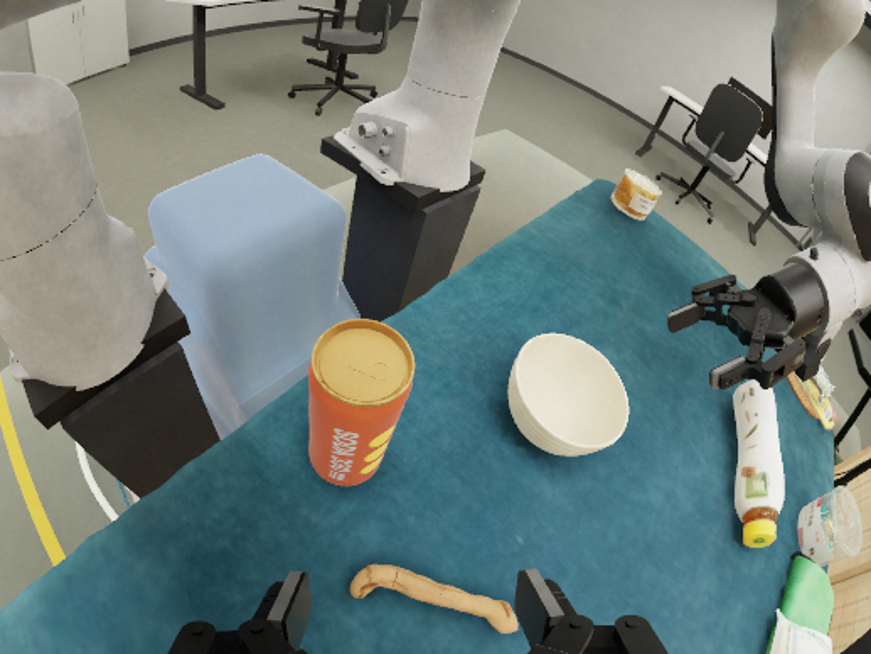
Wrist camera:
> The red can seen at 371,361 sits on which side of the fingers, left or right?
It's left for the red can seen at 371,361.
> Figure out if the end effector must move up or down in its own image frame to point at point 41,343.
Shift up, then it points at point 41,343.
> how much do we shift the wrist sideways to center the fingers on the white bottle seen at 767,499
Maybe 39.4cm right.
> If the gripper were to line up with point 118,268, would it shift left or right?
Left.
